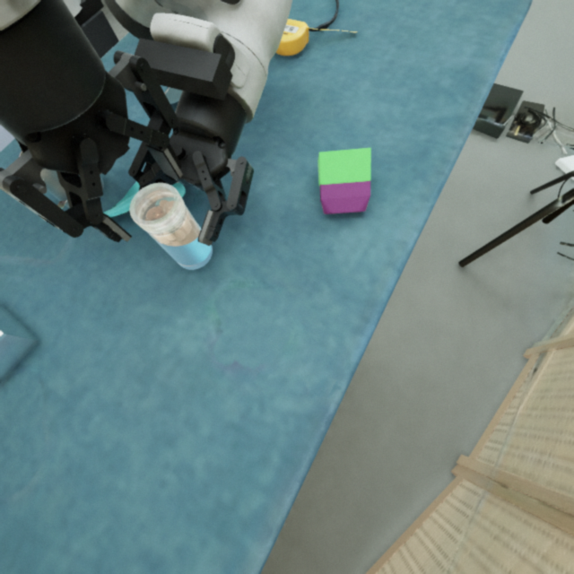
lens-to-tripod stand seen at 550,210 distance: 89.9cm
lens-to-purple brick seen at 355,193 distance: 37.1cm
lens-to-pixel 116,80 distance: 21.2cm
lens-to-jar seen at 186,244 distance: 33.7cm
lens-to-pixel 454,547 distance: 67.8cm
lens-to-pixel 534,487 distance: 63.4cm
